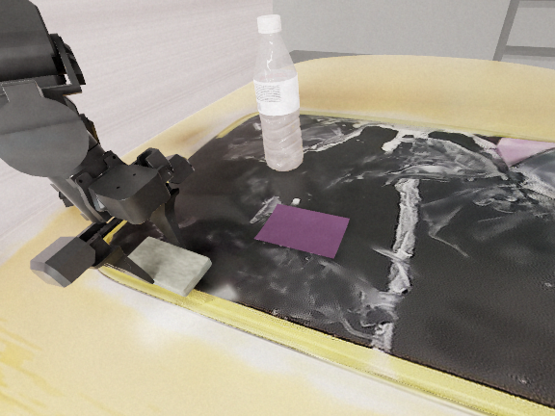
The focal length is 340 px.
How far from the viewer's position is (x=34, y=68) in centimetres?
30.2

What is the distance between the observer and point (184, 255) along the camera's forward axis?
1.378 feet

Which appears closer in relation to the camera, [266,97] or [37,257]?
[37,257]

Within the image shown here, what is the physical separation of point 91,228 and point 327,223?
0.274m

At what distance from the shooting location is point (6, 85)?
23.9 centimetres

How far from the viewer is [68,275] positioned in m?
0.315

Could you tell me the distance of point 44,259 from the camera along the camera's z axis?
31.8 centimetres

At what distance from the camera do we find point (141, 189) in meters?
0.313

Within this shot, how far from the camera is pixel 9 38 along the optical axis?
0.290 metres

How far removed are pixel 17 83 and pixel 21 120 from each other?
25 mm

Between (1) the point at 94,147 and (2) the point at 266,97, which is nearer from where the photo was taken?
(1) the point at 94,147

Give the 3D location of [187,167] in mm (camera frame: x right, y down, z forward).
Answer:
(-108, -49, 414)

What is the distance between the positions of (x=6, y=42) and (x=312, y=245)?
1.145 ft

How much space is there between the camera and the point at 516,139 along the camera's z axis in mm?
593

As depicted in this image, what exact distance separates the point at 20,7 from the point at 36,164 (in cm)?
15.7

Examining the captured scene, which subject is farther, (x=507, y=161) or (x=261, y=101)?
(x=507, y=161)

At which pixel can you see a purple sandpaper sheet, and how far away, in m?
[295, 226], 0.453 m

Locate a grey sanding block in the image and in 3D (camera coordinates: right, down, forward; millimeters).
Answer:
[184,275], at (-107, 79, 397)

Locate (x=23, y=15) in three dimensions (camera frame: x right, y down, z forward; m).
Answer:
(-0.217, -0.164, 0.302)

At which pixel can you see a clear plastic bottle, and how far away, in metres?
(272, 66), 0.461 metres
